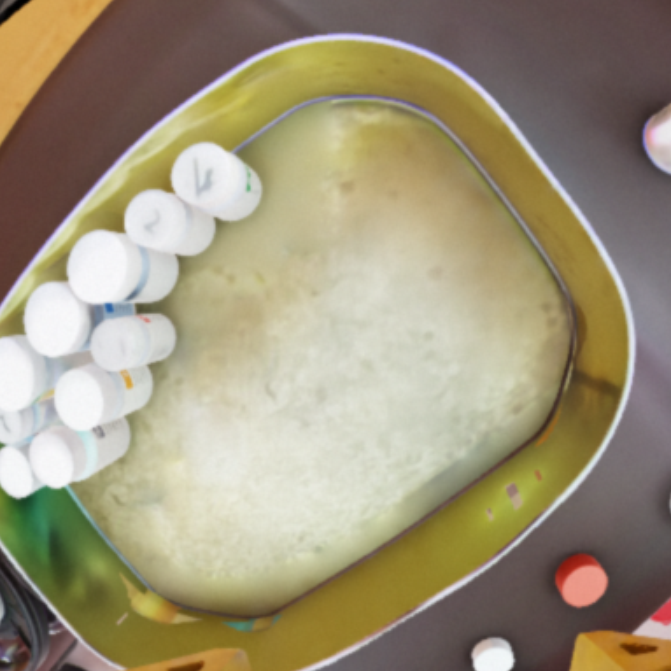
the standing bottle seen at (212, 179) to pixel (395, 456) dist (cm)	15.7
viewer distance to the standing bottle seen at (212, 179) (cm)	21.4
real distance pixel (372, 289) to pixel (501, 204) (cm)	7.6
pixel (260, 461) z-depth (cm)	26.9
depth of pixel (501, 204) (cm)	24.6
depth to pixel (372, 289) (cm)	25.7
